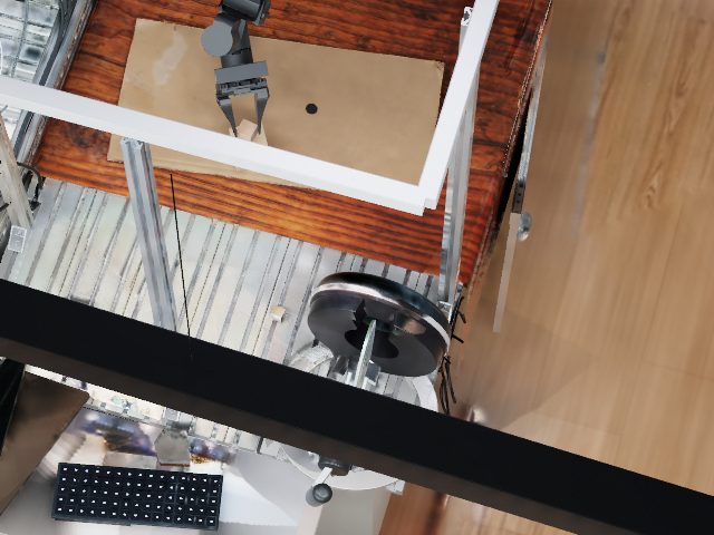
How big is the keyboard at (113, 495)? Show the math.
Actual span ≈ 28.4 cm
Endpoints: (54, 491), (220, 504)
Span in the image = √((220 - 54)² + (504 - 491)²) = 167 px
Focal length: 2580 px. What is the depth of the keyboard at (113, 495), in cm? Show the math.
Depth = focal length · actual span / span in the image = 2580 · 28.4 / 167 = 438.8 cm
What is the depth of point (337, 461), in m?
4.255
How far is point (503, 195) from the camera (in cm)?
492.4
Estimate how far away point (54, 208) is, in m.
4.638
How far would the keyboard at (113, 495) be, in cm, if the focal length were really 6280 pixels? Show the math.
Depth = focal length · actual span / span in the image = 6280 · 28.4 / 167 = 1068.0 cm
